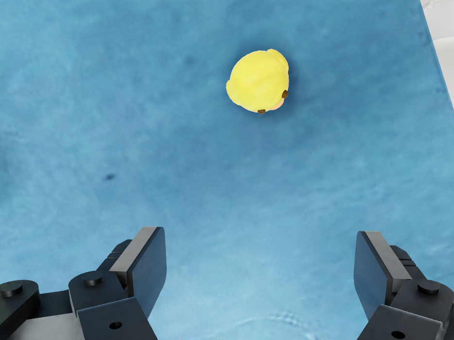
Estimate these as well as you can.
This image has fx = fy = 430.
The move that takes the tool tip to the yellow rubber duck seen at (249, 76), in its own frame, is 0.3 inches left, 2.3 inches up and 3.4 inches forward.
The move that takes the tool tip to the spot at pixel (243, 68), in its own frame, is 0.4 inches left, 2.5 inches up and 3.5 inches forward.
The move that takes the tool tip to the spot at pixel (280, 55), in its own frame, is 0.3 inches right, 2.7 inches up and 3.9 inches forward.
